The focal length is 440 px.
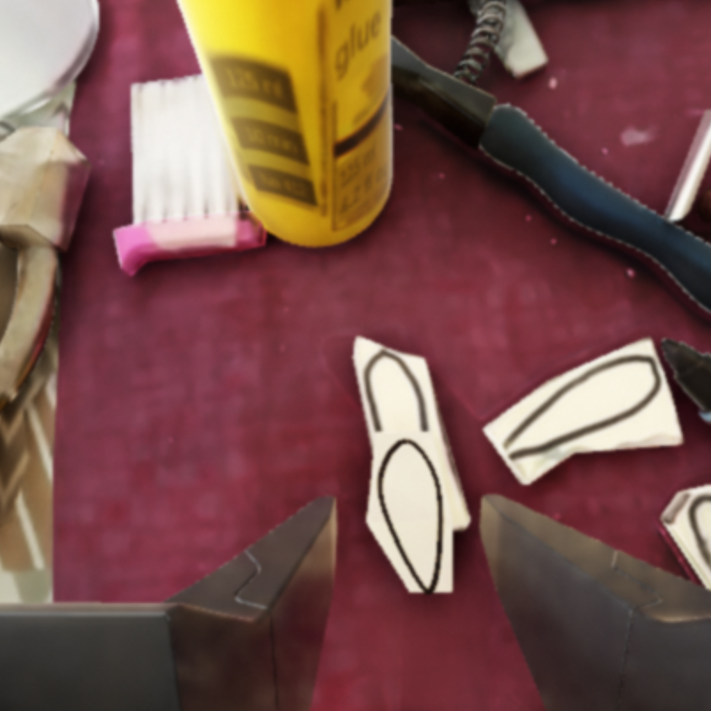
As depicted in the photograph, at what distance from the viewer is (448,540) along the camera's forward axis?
115 mm

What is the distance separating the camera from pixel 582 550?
0.068 metres

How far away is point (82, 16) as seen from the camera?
6.20 inches

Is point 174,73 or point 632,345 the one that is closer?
point 632,345

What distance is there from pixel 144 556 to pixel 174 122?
0.454 ft

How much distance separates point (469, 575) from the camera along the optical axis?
120 millimetres

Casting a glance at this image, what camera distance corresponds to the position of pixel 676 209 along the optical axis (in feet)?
0.421

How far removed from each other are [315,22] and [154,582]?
141 mm

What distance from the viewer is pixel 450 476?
0.123 m

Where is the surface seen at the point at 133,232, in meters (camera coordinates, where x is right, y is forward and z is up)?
(-0.070, 0.141, 0.037)

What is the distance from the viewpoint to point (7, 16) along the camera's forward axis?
13.6 centimetres

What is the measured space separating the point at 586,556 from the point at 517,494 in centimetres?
6.2

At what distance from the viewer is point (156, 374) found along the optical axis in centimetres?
13.8

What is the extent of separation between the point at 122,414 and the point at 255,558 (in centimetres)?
9.1

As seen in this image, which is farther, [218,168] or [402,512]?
[218,168]

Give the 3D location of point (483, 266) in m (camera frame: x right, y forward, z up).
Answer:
(0.041, 0.144, 0.027)
